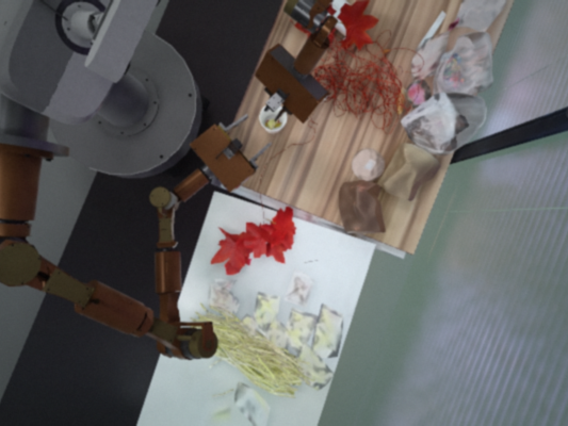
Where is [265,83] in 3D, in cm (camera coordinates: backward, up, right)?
(-101.3, 29.1, -4.0)

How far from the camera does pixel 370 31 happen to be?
48.98 inches

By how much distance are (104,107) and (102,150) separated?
0.949 ft

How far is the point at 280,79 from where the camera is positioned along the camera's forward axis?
3.203 feet

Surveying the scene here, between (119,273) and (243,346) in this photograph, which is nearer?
(243,346)

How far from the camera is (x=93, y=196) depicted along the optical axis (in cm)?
195.8

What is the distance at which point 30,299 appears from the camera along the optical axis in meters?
1.95

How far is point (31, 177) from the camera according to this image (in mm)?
786

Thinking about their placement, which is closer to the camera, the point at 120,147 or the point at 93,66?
the point at 93,66

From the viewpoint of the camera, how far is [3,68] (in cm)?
67.1

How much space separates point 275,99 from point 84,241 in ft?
4.35

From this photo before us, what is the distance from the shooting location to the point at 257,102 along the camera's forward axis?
48.56 inches

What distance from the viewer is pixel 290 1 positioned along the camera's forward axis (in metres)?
0.82

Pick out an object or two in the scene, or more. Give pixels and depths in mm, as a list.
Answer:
- dark brown crumpled sheet [363,217]: 1176 mm

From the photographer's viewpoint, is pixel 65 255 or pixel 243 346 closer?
pixel 243 346

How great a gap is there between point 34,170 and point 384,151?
33.50 inches

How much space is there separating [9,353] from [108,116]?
47.06 inches

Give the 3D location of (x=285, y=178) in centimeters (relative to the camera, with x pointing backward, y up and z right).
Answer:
(-123.5, 9.5, 0.3)
